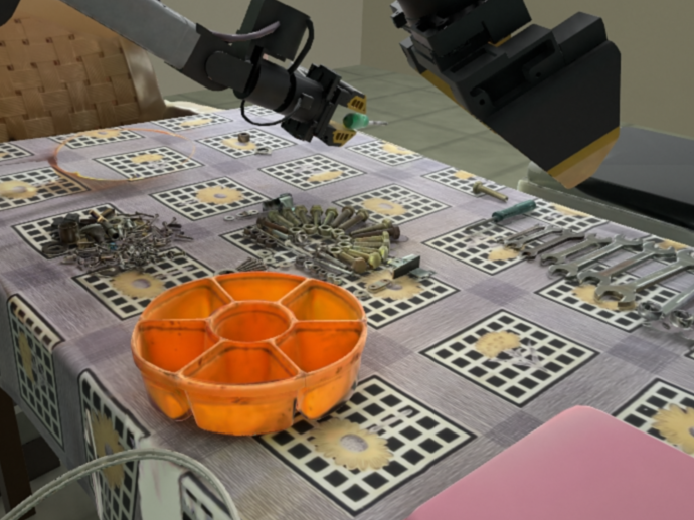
Q: What's the camera's distance to the ring spanner seen at (664, 311)?
A: 0.753 meters.
Q: Next: the teal screwdriver seen at (530, 203) or the white cable seen at (179, 459), which is closer to the camera?
A: The white cable.
Q: How far from the camera would you say the orange divided tray seen at (220, 375) is?
A: 0.590 meters.
Q: Where along the depth axis is pixel (314, 324), counting from the camera?
A: 0.623 meters.
Q: Tell me which of pixel (263, 285) and pixel (548, 473) is more distant from the lens.
A: Pixel (263, 285).
Q: Give me the range from the camera to pixel (258, 392).
A: 0.539 meters.
